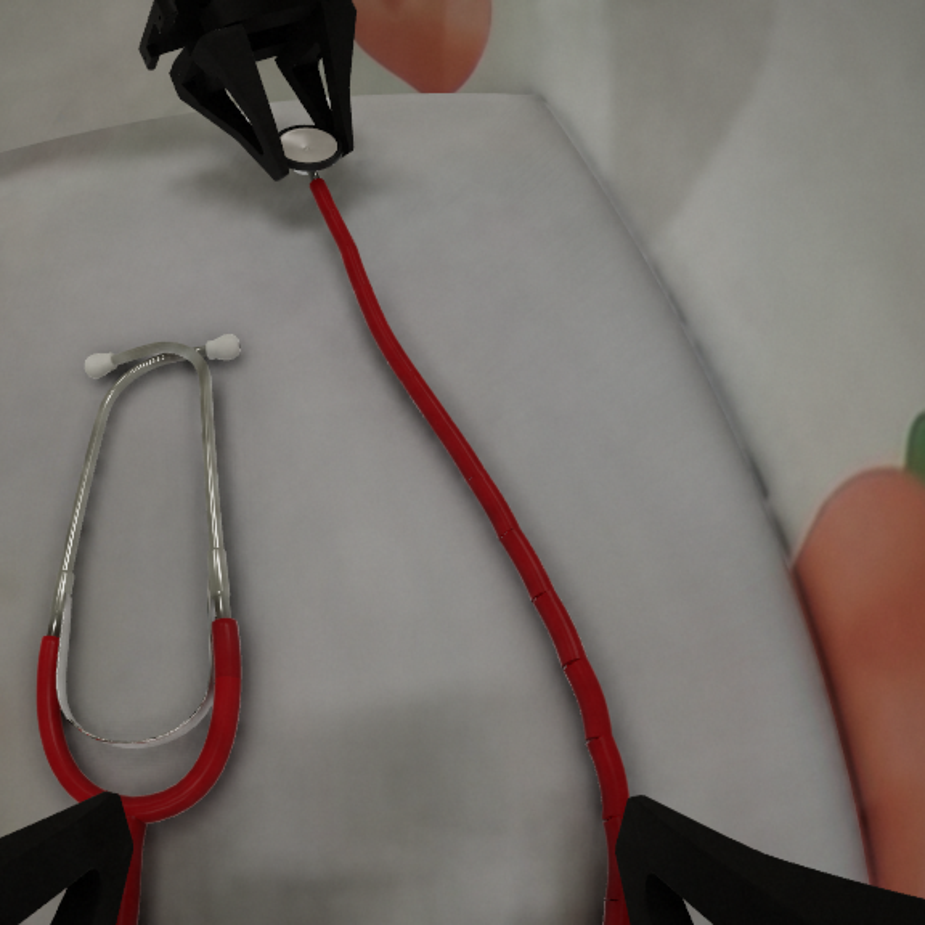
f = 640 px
Query: How far would the fingers have to move in a straight line to touch the red stethoscope at (204, 770)?
1) 16 cm
2) 9 cm
3) 30 cm
4) 55 cm
Result: 2
Query: How far would the fingers have to move in a straight line to touch the stethoscope hose at (569, 638)?
1) 22 cm
2) 10 cm
Result: 2
Query: How far would the fingers have to move in a straight line to touch the spot at pixel (301, 264)?
1) 27 cm
2) 13 cm
Result: 1
